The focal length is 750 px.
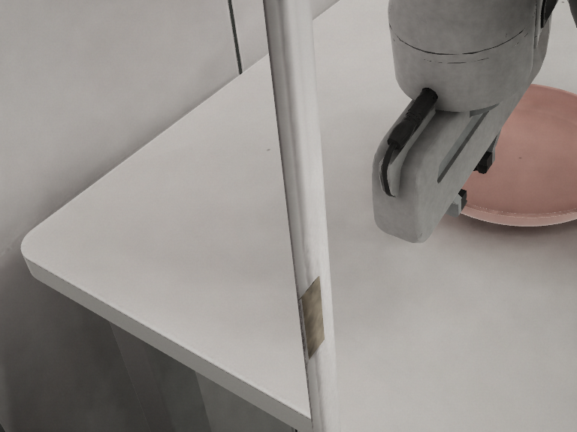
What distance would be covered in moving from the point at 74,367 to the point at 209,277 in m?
0.301

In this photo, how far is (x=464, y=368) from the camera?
0.509m

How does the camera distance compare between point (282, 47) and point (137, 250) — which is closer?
point (282, 47)

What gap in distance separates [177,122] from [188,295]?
24.5 centimetres

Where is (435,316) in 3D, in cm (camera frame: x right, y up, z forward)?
(10.7, -7.3, 54.6)

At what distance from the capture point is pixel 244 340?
54.4cm

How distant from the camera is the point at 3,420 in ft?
2.512

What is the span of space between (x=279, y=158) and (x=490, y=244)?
0.706ft

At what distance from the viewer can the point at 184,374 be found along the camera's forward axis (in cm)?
78.5

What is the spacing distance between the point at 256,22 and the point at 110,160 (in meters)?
0.229

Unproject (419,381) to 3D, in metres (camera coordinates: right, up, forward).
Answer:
(0.088, -0.111, 0.505)

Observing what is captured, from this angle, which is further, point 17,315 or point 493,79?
point 17,315

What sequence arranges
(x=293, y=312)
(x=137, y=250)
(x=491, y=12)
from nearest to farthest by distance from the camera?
(x=491, y=12) → (x=293, y=312) → (x=137, y=250)

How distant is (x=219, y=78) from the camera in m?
0.810

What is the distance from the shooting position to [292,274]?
0.591 metres

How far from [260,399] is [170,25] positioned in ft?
1.274

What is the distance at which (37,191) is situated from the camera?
68.7cm

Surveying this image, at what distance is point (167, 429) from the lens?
816mm

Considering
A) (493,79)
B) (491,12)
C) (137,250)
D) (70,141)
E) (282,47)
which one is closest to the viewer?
(282,47)

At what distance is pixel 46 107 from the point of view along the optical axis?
65.9 cm

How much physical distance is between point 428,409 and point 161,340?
204 mm

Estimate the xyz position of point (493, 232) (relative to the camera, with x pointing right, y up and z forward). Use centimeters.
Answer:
(16.6, -1.3, 60.7)

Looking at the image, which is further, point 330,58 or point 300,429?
point 330,58
